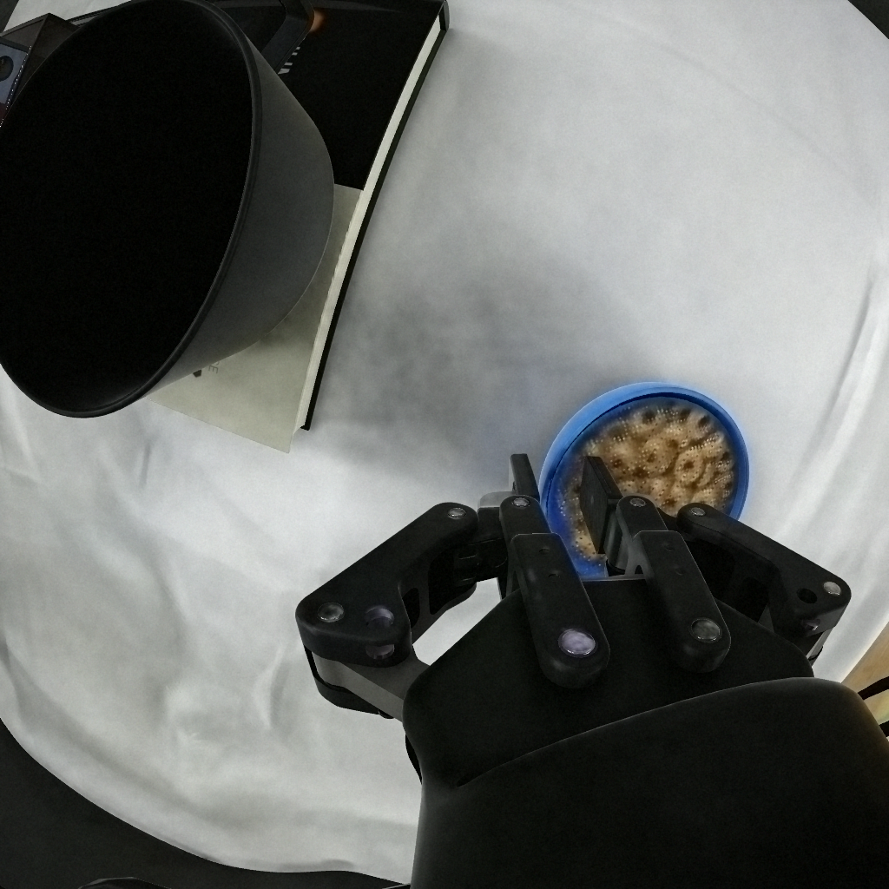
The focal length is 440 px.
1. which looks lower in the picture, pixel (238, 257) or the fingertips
the fingertips
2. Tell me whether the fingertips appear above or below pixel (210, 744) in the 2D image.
above
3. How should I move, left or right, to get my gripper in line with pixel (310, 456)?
left
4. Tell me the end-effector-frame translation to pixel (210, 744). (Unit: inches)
left 10.2 inches / down 11.7 inches / forward 0.3 inches
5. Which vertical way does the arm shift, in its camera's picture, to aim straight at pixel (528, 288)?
up
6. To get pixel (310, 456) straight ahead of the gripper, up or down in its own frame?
down
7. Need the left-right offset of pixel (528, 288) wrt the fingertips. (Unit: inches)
left 0.3 inches
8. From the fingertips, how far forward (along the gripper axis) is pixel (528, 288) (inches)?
1.7 inches
